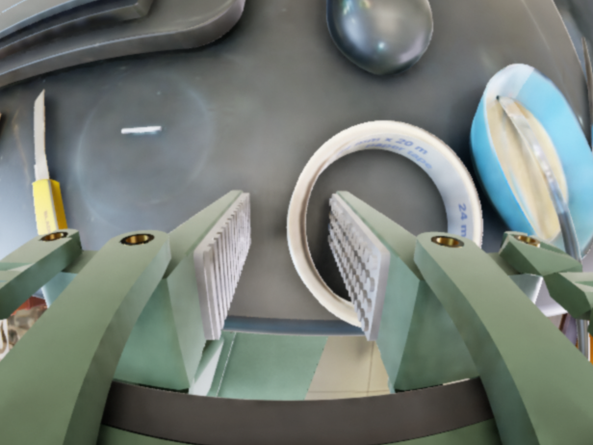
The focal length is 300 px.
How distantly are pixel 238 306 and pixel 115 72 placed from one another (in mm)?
153

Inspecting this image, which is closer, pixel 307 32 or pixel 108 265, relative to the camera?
pixel 108 265

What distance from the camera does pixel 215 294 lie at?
0.198 feet

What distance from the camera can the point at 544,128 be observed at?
134mm

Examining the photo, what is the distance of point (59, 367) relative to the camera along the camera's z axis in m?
0.015

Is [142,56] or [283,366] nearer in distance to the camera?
[142,56]

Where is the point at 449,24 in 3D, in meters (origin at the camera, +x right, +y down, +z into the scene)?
(0.102, -0.132, 0.150)

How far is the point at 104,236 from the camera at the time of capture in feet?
0.435

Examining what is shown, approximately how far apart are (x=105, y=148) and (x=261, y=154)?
8.8 cm

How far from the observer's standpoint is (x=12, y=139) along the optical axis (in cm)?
13.4

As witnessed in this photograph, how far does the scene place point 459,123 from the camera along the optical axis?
0.144 m

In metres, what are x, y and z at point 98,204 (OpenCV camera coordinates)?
(-0.105, -0.010, 0.134)

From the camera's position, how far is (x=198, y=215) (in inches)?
3.11

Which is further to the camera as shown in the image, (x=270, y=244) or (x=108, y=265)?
(x=270, y=244)

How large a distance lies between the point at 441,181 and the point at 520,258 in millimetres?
100

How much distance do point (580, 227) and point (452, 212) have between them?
0.091 metres

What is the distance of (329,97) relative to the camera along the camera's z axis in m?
0.142

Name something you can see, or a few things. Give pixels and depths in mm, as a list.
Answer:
- yellow utility knife (44, 210): 122 mm
- white tape roll (444, 167): 124 mm
